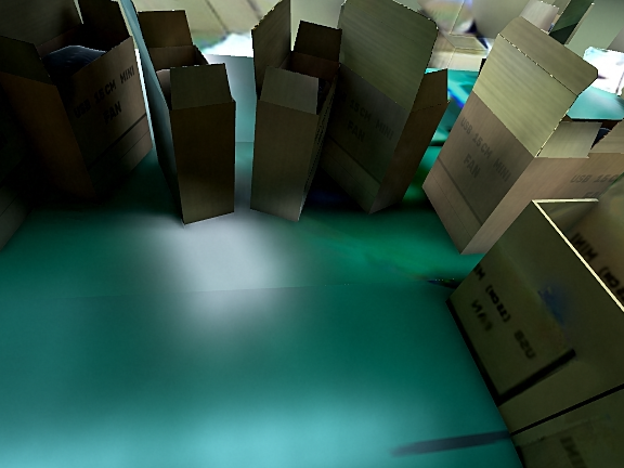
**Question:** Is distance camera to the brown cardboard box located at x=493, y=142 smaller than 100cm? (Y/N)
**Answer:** Y.

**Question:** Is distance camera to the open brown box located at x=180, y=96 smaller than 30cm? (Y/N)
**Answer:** N.

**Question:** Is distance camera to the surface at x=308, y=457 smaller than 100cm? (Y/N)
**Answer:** Y.

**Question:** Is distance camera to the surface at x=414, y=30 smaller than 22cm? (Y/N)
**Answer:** N.

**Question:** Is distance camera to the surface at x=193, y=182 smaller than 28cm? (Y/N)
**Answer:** N.

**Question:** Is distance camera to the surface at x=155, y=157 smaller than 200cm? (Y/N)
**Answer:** Y.

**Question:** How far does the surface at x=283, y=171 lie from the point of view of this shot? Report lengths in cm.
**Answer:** 62.7

